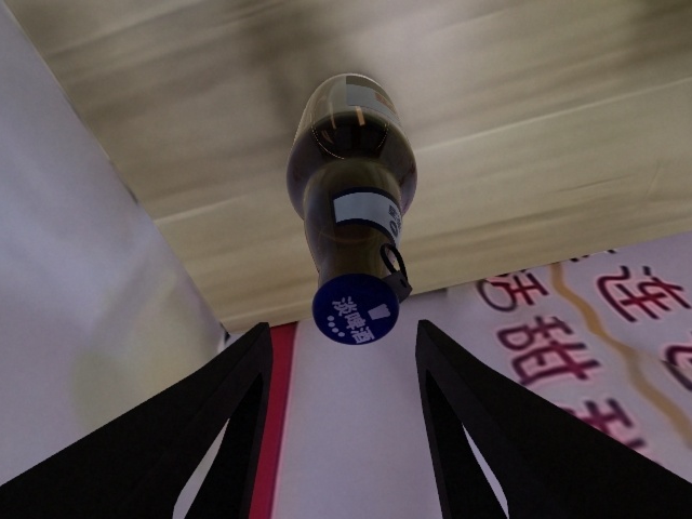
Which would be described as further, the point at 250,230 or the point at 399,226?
the point at 250,230

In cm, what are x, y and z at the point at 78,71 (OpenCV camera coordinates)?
(-19.5, -13.7, 27.9)

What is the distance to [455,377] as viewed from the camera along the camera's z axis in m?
0.077

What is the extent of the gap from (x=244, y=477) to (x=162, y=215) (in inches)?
12.23

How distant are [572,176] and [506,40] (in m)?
0.133

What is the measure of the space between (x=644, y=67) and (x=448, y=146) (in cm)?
14.9

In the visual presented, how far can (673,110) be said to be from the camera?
0.293 m

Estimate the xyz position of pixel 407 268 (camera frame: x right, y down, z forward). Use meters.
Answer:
(0.063, 0.009, 0.384)

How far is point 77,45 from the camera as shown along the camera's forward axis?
269mm

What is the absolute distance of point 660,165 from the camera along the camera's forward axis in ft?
1.048

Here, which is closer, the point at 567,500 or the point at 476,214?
the point at 567,500

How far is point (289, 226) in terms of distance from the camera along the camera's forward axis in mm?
355

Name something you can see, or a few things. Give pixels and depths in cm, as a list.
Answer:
- brown beer bottle [356, 137]: 17.5 cm

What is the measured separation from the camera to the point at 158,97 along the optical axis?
0.948 feet

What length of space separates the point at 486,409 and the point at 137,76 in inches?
12.71

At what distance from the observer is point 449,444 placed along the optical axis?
0.303ft

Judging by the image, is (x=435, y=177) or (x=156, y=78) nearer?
(x=156, y=78)

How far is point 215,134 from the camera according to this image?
1.001 feet
